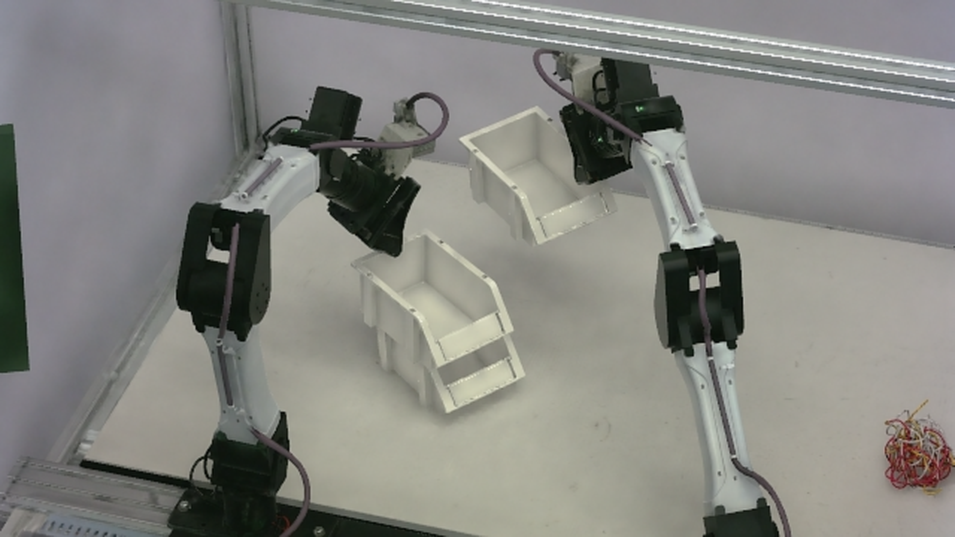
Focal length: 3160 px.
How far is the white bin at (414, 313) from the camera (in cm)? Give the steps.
Real size ≈ 16.3 cm
Edge pixels: (370, 326), (484, 272)
Size in pixels = √((484 - 370)² + (326 - 272)²) = 126 px
Depth = focal length · real size / size in pixels = 3160 · 16.3 / 126 = 408.8 cm
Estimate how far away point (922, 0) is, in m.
4.03
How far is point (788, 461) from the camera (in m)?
3.88
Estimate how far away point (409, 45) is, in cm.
433.0
